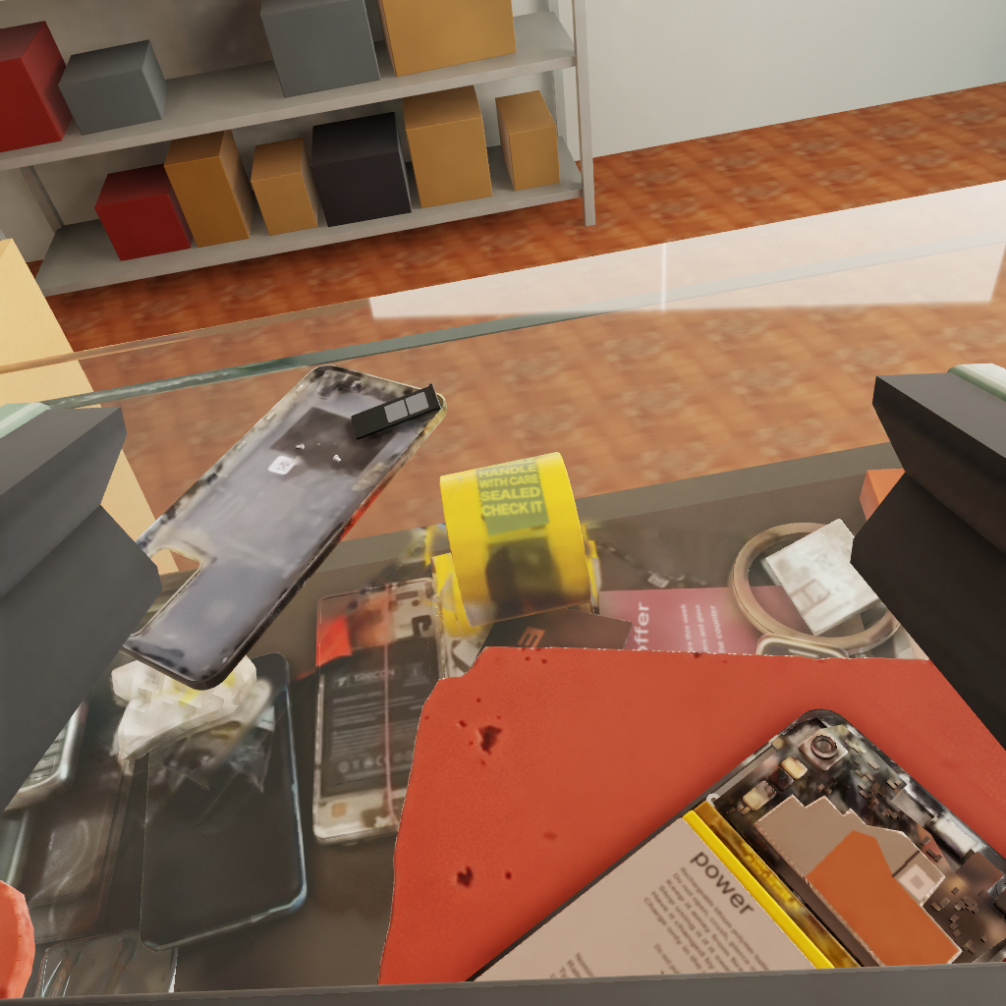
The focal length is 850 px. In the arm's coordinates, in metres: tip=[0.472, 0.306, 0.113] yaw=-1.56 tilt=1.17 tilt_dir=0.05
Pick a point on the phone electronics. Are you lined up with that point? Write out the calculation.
Phone electronics: at (829, 814)
Where the gripper would land, going straight down: (575, 904)
Gap right in the picture ≈ 0.070 m
Gap up in the picture ≈ 0.018 m
Picture right, in the arm's axes = (cos(yaw), sin(yaw)) = (cos(-1.56), sin(-1.56)) = (0.011, -1.000)
Picture up, in the arm's axes = (-sin(yaw), cos(yaw)) = (1.000, 0.011)
Move = gap right · picture right + gap up · picture up = 0.070 · (0.011, -1.000) + 0.018 · (1.000, 0.011) = (0.019, -0.070) m
New position = tip + move = (0.472, 0.306) + (0.019, -0.070) = (0.491, 0.236) m
Length of the move = √(0.019² + (-0.070)²) = 0.073 m
Lined up (within 0.02 m)? 0.073 ≥ 0.02, so no
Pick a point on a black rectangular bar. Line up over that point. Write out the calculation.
Black rectangular bar: at (424, 402)
Where the gripper would land, going straight down: (575, 904)
Gap right in the picture ≈ -0.048 m
Gap up in the picture ≈ 0.215 m
Picture right, in the arm's axes = (cos(yaw), sin(yaw)) = (cos(-1.56), sin(-1.56)) = (0.011, -1.000)
Picture up, in the arm's axes = (-sin(yaw), cos(yaw)) = (1.000, 0.011)
Move = gap right · picture right + gap up · picture up = -0.048 · (0.011, -1.000) + 0.215 · (1.000, 0.011) = (0.214, 0.050) m
New position = tip + move = (0.472, 0.306) + (0.214, 0.050) = (0.686, 0.356) m
Length of the move = √(0.214² + 0.050²) = 0.220 m
Lined up before moving (within 0.02 m)? 0.220 ≥ 0.02, so no
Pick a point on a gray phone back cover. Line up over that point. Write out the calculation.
Gray phone back cover: at (256, 561)
Where the gripper would land, going straight down: (575, 904)
Gap right in the picture ≈ -0.113 m
Gap up in the picture ≈ 0.137 m
Picture right, in the arm's axes = (cos(yaw), sin(yaw)) = (cos(-1.56), sin(-1.56)) = (0.011, -1.000)
Picture up, in the arm's axes = (-sin(yaw), cos(yaw)) = (1.000, 0.011)
Move = gap right · picture right + gap up · picture up = -0.113 · (0.011, -1.000) + 0.137 · (1.000, 0.011) = (0.136, 0.115) m
New position = tip + move = (0.472, 0.306) + (0.136, 0.115) = (0.608, 0.421) m
Length of the move = √(0.136² + 0.115²) = 0.178 m
Lined up before moving (within 0.02 m)? 0.178 ≥ 0.02, so no
